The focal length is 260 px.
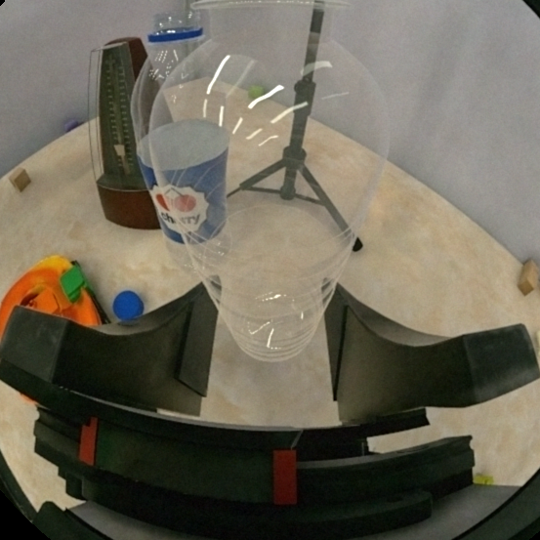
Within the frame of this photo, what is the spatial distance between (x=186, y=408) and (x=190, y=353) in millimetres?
25

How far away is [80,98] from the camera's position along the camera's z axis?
1.296ft

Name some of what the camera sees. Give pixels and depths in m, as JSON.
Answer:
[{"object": "clear bottle", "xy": [250, 112], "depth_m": 0.034}]

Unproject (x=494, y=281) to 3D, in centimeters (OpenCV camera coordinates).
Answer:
(33.7, 2.6, 28.9)

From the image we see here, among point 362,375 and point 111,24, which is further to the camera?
point 111,24

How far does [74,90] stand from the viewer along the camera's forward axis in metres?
0.369

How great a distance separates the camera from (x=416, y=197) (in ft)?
1.188

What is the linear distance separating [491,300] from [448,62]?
351 millimetres

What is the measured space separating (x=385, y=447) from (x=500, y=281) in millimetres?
309

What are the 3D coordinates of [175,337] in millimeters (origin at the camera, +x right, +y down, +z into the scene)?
(-34, 25, 88)

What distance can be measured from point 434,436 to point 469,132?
409 millimetres

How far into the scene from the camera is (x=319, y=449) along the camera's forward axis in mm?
65

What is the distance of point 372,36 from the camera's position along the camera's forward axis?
0.265m

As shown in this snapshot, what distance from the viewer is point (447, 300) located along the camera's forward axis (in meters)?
0.268

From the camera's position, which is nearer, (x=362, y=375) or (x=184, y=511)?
(x=184, y=511)

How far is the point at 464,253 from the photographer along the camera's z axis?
311 mm

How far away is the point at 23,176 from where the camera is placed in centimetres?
28.7

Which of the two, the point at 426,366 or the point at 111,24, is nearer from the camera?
the point at 426,366
